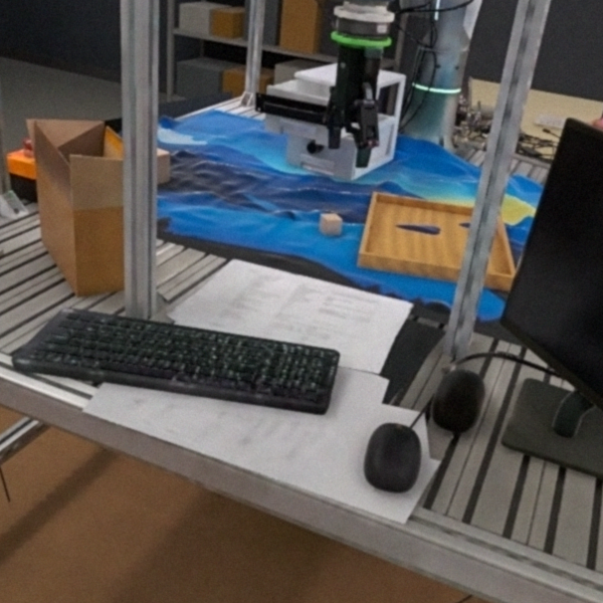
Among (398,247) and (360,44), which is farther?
(398,247)

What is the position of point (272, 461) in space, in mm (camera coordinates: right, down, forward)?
(-30, 166, 740)

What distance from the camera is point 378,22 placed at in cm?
105.6

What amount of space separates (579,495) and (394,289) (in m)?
0.47

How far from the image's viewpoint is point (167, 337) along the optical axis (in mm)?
899

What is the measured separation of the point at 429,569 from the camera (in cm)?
68.1

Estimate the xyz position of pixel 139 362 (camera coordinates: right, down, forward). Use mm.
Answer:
(-191, 73, 852)

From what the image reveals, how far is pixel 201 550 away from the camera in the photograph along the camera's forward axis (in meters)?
1.58

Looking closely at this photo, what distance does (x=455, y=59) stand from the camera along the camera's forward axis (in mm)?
1693

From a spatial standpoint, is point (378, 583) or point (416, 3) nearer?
point (378, 583)

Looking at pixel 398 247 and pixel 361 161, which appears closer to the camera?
pixel 361 161

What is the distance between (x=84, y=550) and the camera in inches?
61.16

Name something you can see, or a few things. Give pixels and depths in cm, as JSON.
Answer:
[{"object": "computer mouse", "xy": [397, 443], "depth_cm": 73.6}, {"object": "black keyboard", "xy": [231, 380], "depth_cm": 83.6}, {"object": "wooden tray wall", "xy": [377, 259], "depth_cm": 117.9}]

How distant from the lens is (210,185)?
4.814 ft

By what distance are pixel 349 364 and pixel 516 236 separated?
24.30 inches

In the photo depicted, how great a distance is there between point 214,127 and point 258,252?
0.76 m

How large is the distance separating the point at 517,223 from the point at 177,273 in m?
0.71

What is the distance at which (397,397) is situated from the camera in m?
0.89
